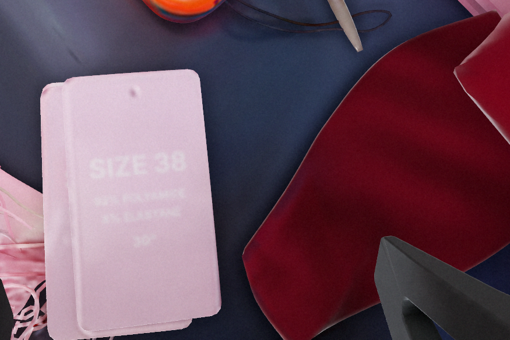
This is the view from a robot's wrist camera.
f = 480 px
- How far should I advance the hand so its fingertips are level with the spot at (11, 207)? In metres, please.
- 0.067 meters.
- How far should I advance the hand so its fingertips are level with the spot at (112, 188)? In metres, please.
- 0.053 meters.
- How far should I advance the hand so its fingertips are level with the spot at (303, 208)? In metres, please.
- 0.062 meters.
